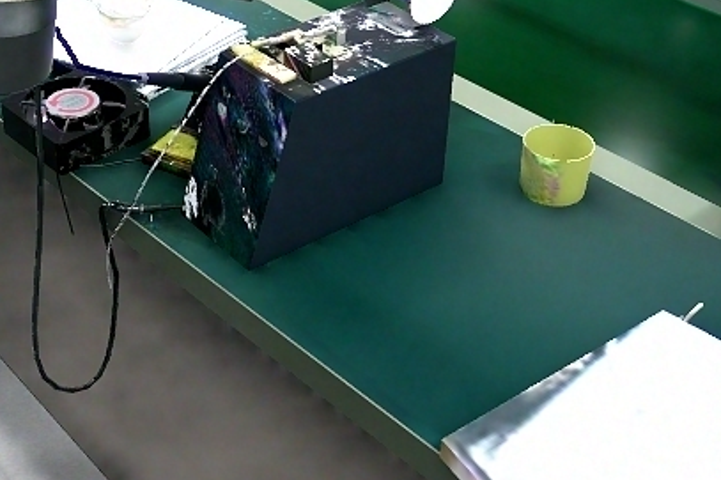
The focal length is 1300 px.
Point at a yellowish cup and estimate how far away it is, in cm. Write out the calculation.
Location: (557, 167)
Edge pixels: (522, 157), (589, 171)
Apparent size = √((589 − 522)² + (171 − 157)²) = 68 px
Real size ≈ 6.6 cm
Distance from the camera = focal length × real size ÷ apparent size = 1300 × 6.6 ÷ 68 = 126.2 cm
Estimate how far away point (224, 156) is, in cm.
123.1
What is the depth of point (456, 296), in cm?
117.8
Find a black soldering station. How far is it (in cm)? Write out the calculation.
Location: (298, 190)
Edge pixels: (207, 236), (437, 28)
Apparent size = √((437 − 207)² + (236 − 28)²) = 310 px
Real size ≈ 29.7 cm
Distance from the camera = focal length × real size ÷ apparent size = 1300 × 29.7 ÷ 310 = 124.5 cm
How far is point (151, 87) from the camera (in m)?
1.48
